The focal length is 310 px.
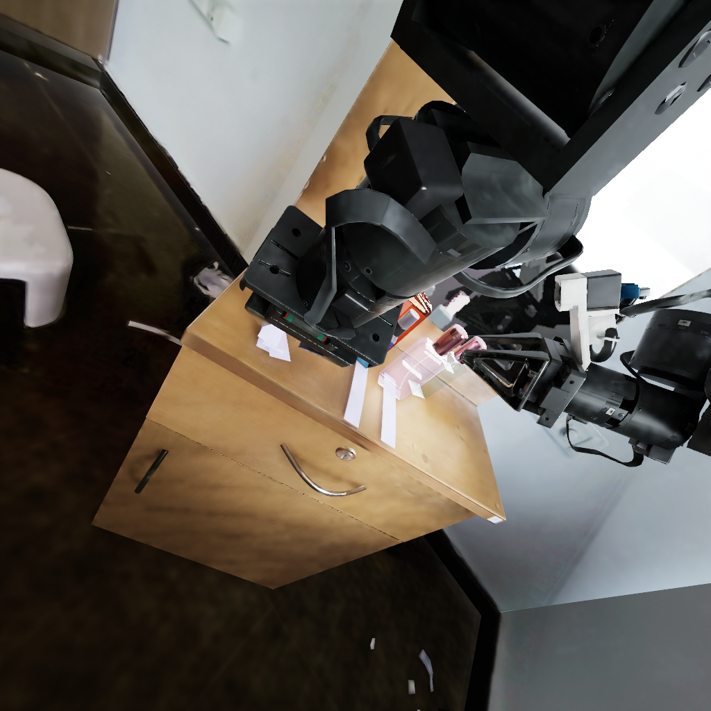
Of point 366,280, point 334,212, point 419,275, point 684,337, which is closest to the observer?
point 334,212

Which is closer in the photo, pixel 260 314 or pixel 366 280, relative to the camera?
pixel 366 280

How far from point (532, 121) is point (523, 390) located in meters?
0.269

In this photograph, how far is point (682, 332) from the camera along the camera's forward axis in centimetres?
27.7

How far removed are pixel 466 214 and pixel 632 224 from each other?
31.9 centimetres

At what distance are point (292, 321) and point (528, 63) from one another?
0.479 ft

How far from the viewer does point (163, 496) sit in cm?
44.5

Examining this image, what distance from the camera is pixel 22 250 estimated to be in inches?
24.13

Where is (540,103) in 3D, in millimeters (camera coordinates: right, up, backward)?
(50, 68, -83)

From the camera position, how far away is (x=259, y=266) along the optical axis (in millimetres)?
172

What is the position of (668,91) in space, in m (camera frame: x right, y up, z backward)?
(0.070, 0.059, -0.069)

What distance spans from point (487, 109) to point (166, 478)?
493 millimetres

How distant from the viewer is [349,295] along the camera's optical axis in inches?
5.78

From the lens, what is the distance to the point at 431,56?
0.095 meters

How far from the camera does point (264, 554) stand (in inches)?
21.34

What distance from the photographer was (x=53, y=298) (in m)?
0.700

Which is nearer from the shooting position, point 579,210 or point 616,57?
point 616,57
